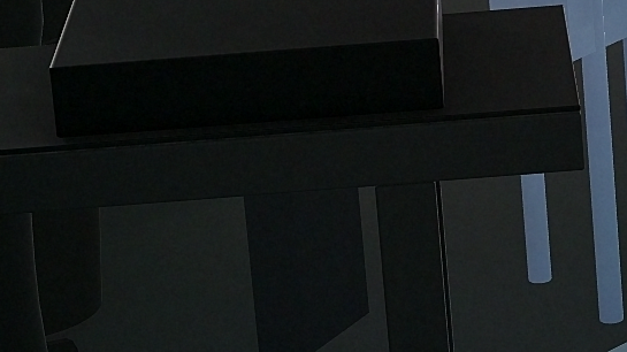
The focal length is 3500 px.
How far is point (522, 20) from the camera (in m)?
2.522
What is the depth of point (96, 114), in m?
2.330
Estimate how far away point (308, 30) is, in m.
2.360
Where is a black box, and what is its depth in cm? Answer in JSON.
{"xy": [184, 37], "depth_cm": 236.8}
